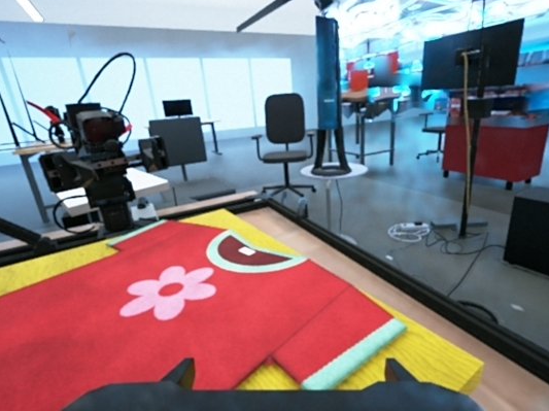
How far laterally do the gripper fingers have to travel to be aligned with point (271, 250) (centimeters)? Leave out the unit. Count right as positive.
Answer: -2.9
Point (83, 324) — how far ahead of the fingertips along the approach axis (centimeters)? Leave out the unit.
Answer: 14.4
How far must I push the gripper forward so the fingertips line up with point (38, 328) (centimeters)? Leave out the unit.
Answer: 14.3
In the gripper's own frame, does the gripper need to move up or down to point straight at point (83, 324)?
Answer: down
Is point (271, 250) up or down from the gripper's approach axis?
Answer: down
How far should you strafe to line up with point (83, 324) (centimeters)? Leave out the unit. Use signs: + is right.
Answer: -20.0
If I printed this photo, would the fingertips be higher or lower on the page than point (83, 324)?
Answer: lower
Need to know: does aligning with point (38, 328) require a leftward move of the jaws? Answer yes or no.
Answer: yes
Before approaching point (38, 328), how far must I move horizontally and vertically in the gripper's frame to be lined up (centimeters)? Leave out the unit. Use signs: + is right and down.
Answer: (-24.4, 8.8)
